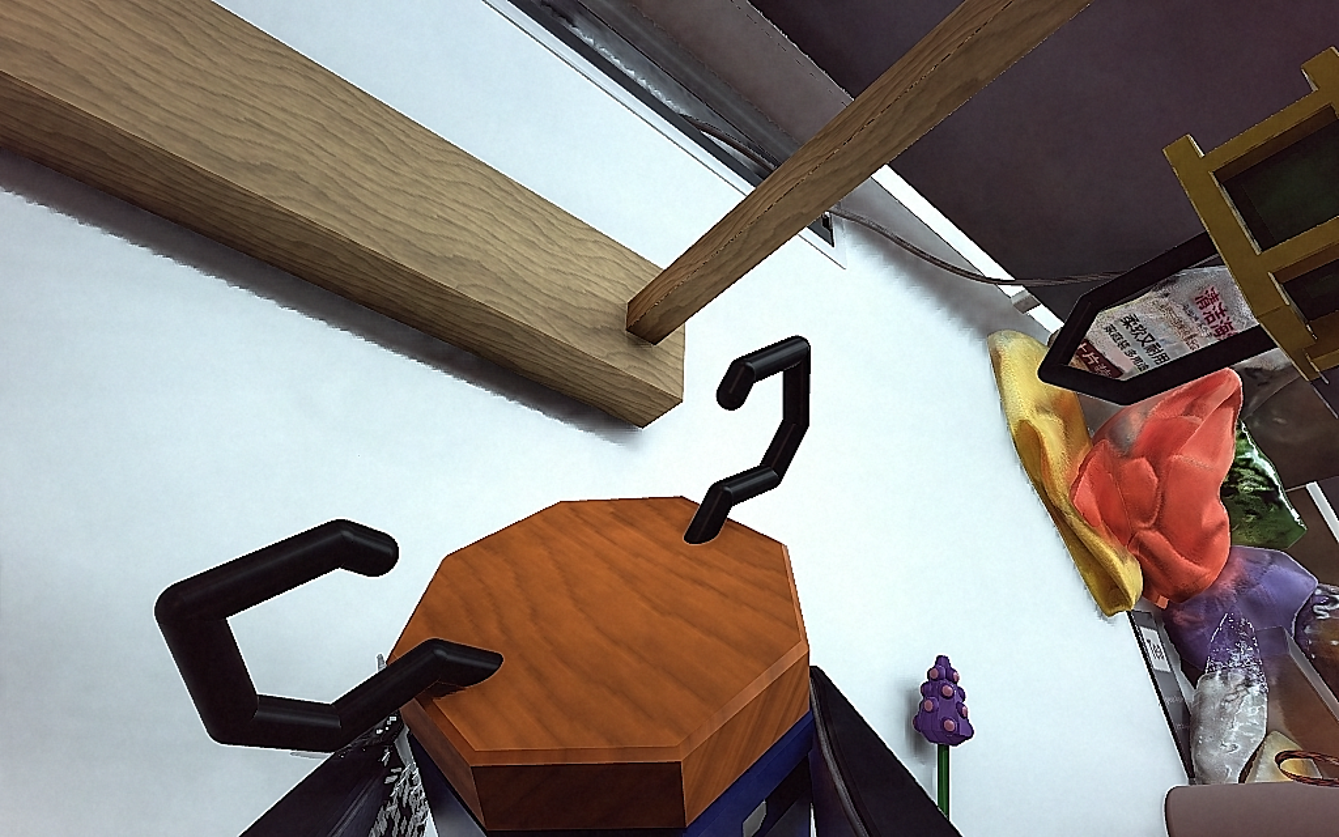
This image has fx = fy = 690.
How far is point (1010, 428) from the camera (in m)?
0.592
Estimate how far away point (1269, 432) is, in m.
0.704
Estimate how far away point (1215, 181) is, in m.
0.109
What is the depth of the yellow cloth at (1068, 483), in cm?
58.7
